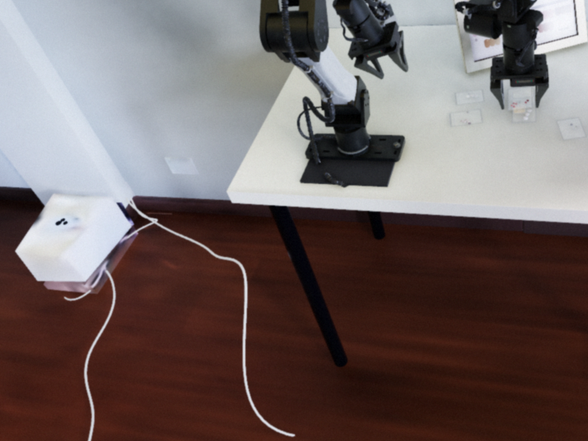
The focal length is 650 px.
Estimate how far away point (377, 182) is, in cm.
124.5
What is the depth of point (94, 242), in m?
2.19
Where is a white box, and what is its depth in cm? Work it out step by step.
Pixel: (76, 244)
Edges: (35, 278), (104, 196)
Size in the image = sqrt((104 - 35)^2 + (278 - 196)^2) = 107 px
True size: about 35.4 cm
Distance = focal length * true size / size in the image = 650 * 35.4 / 107 = 215.0 cm
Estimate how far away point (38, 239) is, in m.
2.20
